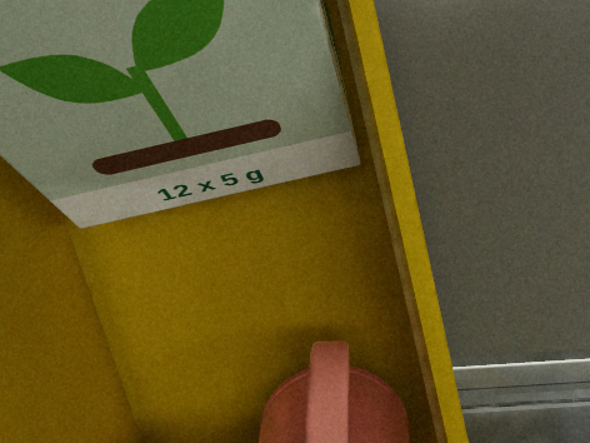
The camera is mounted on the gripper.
nearest to cam (pixel (x=204, y=347)|pixel (x=219, y=50)):
pixel (x=219, y=50)
which nearer pixel (x=175, y=268) or pixel (x=35, y=100):
pixel (x=35, y=100)
pixel (x=170, y=237) distance to camera:
244 mm
more distant: pixel (x=5, y=13) or pixel (x=394, y=267):
pixel (x=394, y=267)
